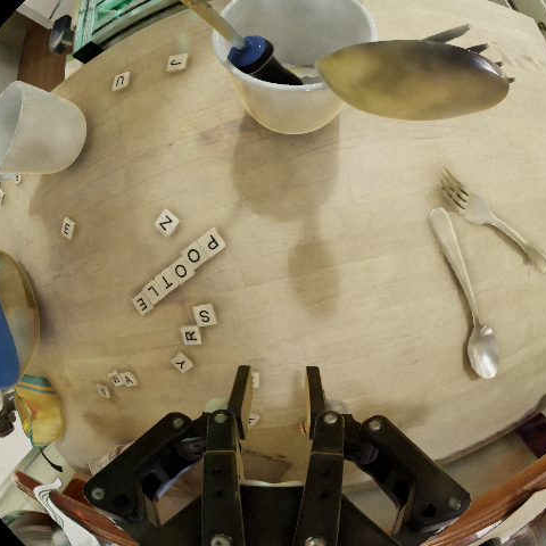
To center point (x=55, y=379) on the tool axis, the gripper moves 35 centimetres left and 13 centimetres down.
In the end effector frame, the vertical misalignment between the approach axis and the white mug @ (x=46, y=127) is 18 centimetres up.
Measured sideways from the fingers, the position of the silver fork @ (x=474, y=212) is 18 centimetres right.
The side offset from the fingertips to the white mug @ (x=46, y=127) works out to 20 centimetres left.
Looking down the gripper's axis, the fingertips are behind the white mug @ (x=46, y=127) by 3 centimetres.
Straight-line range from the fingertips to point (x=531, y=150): 34 centimetres.
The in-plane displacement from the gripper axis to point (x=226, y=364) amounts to 5 centimetres left and 5 centimetres down.
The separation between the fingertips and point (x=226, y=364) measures 11 centimetres.
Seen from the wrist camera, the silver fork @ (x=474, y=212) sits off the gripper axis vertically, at 10 centimetres up.
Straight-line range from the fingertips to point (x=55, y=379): 39 centimetres.
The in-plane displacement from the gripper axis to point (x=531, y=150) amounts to 28 centimetres right and 18 centimetres up.
